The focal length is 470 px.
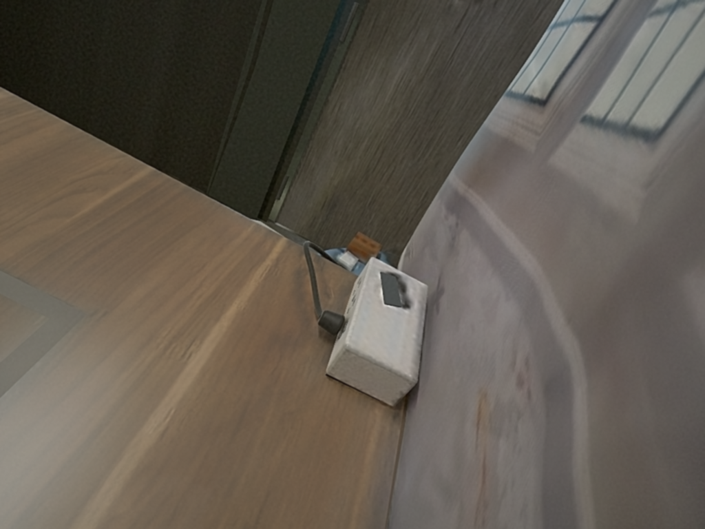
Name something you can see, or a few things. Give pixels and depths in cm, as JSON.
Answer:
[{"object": "orange box", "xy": [357, 248], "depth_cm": 141.5}, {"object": "white power strip", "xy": [378, 368], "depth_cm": 40.5}]

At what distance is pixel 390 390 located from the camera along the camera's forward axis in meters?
0.418

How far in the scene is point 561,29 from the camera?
0.478 metres

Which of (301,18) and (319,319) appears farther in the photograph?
(301,18)

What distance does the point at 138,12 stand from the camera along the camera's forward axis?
1597mm

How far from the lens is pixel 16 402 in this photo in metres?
0.306

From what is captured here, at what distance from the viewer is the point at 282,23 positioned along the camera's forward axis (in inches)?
59.37

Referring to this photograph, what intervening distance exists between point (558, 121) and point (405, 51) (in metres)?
1.260

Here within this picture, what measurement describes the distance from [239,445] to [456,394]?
166mm

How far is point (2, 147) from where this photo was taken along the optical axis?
46.2 centimetres

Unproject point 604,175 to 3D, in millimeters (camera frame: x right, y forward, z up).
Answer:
(144, 270, 50)

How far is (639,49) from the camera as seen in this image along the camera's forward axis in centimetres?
30.9

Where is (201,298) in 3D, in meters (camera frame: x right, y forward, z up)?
(-0.138, 0.431, -0.031)

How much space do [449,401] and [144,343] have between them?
0.243 metres

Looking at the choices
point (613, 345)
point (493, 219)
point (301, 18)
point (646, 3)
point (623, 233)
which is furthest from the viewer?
point (301, 18)

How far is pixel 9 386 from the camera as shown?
311 mm

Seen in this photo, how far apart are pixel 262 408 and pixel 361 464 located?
0.298 feet

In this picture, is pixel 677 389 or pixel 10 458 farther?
pixel 10 458
